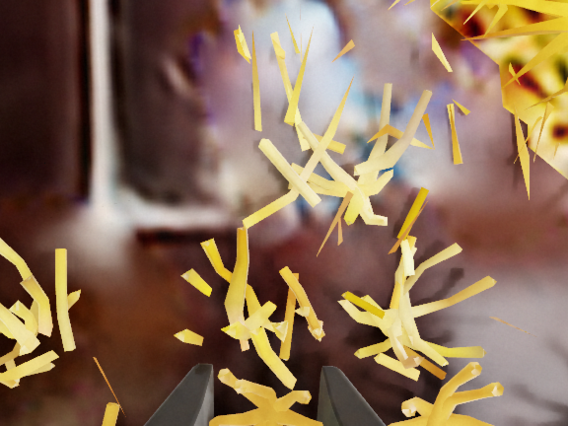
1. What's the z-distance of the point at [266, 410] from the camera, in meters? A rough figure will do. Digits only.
0.11
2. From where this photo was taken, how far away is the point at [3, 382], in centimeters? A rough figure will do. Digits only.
11
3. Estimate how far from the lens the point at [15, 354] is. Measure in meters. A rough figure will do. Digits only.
0.11
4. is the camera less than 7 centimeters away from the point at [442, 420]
no
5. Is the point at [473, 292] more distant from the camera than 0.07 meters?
yes
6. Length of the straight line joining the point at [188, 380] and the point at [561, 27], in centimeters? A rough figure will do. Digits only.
8
